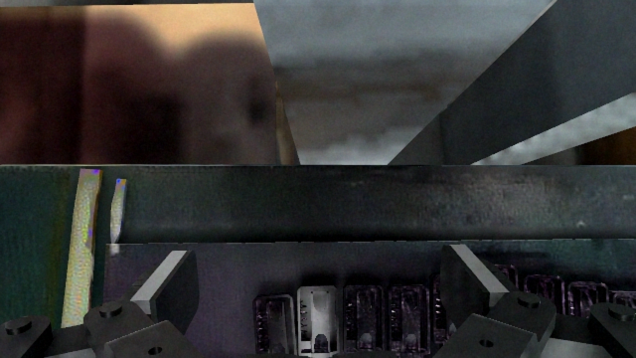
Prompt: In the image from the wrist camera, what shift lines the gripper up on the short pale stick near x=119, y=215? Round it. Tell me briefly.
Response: 9 centimetres to the left and 0 centimetres up, roughly.

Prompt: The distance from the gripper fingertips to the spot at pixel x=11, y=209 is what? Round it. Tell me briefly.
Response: My estimate: 16 centimetres.

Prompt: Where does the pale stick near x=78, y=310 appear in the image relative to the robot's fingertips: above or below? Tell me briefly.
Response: The pale stick near x=78, y=310 appears below the robot's fingertips in the image.

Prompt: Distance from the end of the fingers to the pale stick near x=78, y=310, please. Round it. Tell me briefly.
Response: Close to 12 centimetres.

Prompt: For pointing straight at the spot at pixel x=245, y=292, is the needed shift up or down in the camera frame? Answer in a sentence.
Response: Go down to aim at the spot at pixel x=245, y=292.

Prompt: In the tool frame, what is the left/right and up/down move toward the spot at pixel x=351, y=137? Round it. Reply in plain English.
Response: 4 centimetres to the right and 1 centimetre up, then it's aligned.

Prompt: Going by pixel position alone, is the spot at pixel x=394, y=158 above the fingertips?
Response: Yes.

